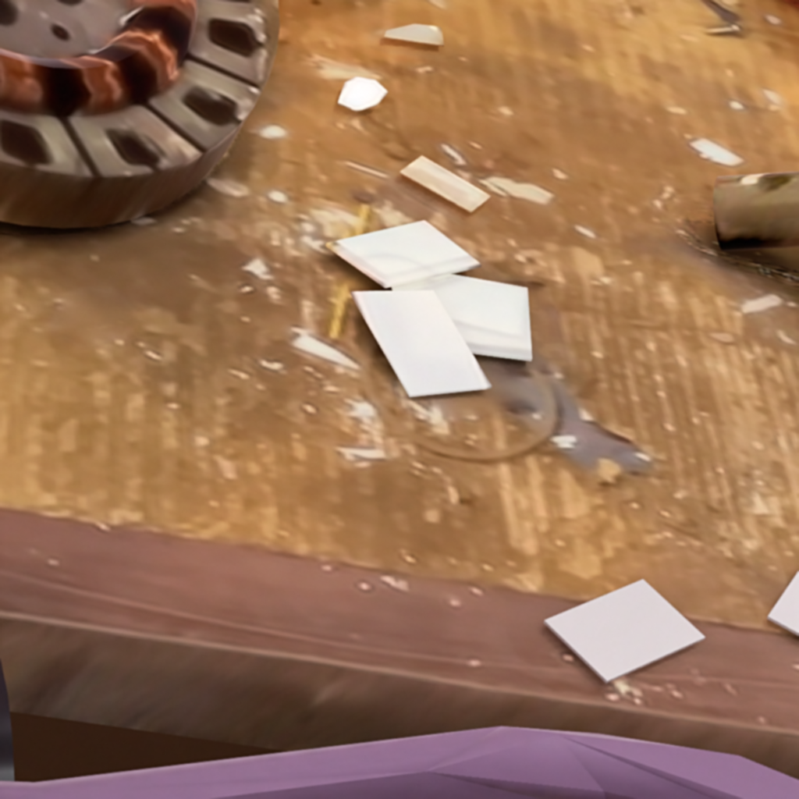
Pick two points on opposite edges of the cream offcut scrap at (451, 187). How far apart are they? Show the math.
Actual size ≈ 1.8 cm
Endpoints: (410, 164), (481, 204)
Size in the image = √((481 - 410)² + (204 - 164)²) = 81 px
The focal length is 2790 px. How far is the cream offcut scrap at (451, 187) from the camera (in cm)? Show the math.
Depth = focal length × actual size / size in the image = 2790 × 1.8 / 81 = 62.0 cm
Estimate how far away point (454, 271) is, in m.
0.549
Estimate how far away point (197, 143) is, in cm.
54.1
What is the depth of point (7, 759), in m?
0.188
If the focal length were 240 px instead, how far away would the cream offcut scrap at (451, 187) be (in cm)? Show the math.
Depth = focal length × actual size / size in the image = 240 × 1.8 / 81 = 5.3 cm
